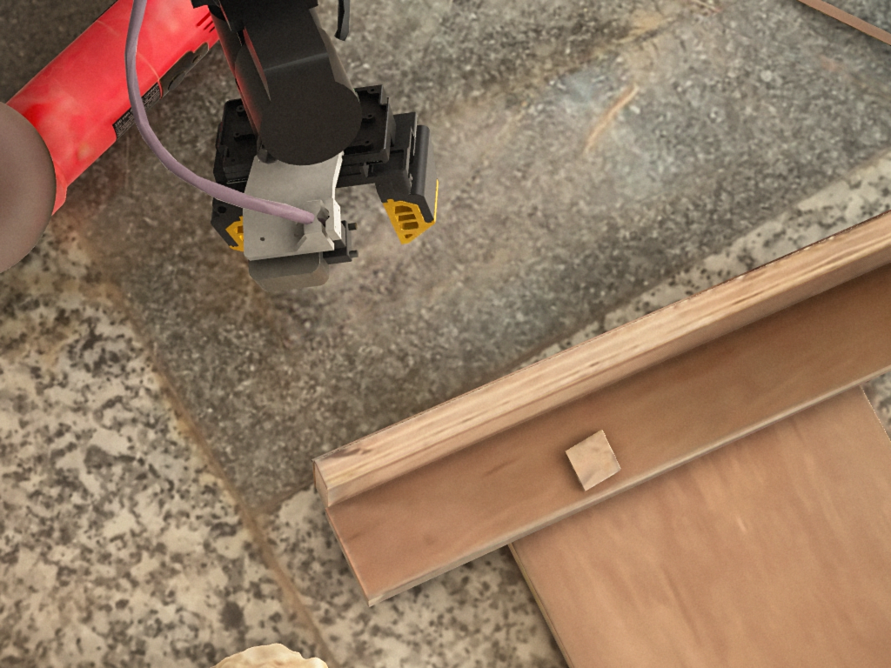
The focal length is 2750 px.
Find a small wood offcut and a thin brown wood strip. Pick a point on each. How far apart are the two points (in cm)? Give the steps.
Small wood offcut: at (588, 461), depth ≈ 175.8 cm
Thin brown wood strip: at (884, 37), depth ≈ 188.6 cm
Gap across the image ≈ 35.3 cm
Depth gap = 188.6 - 175.8 = 12.8 cm
Straight-line distance = √(gap across the image² + depth gap²) = √(35.3² + 12.8²) = 37.5 cm
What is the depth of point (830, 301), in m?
1.795
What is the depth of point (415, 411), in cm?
181.3
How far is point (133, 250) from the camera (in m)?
1.841
